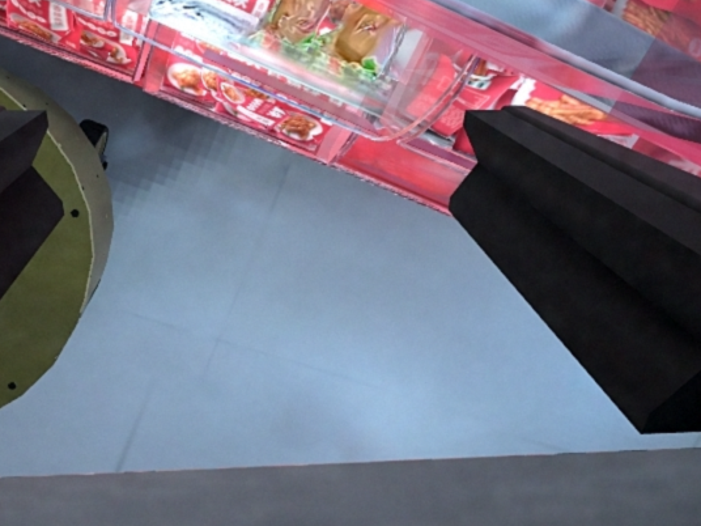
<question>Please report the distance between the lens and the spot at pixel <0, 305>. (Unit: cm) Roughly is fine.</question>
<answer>67 centimetres</answer>
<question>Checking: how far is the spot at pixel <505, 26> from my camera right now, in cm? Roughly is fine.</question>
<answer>13 centimetres</answer>
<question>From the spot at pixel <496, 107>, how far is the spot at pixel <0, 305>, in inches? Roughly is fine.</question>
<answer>29 inches</answer>
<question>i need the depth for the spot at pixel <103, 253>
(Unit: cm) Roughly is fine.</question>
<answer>78 centimetres</answer>
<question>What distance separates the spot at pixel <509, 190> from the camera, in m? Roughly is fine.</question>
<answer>0.09 metres</answer>
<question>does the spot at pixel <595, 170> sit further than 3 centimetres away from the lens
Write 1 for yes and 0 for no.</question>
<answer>1</answer>
